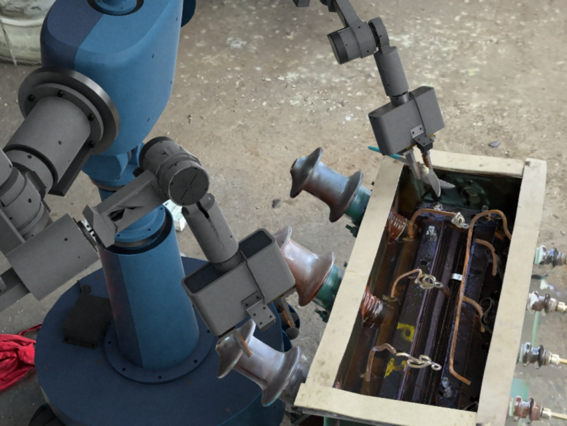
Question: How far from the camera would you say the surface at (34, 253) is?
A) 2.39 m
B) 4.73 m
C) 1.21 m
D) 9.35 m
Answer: C) 1.21 m

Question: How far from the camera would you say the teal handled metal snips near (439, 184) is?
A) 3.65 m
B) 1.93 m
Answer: B) 1.93 m

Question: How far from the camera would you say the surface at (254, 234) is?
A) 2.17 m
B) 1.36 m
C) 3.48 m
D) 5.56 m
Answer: B) 1.36 m

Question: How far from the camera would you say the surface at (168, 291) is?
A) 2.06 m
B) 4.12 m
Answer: A) 2.06 m

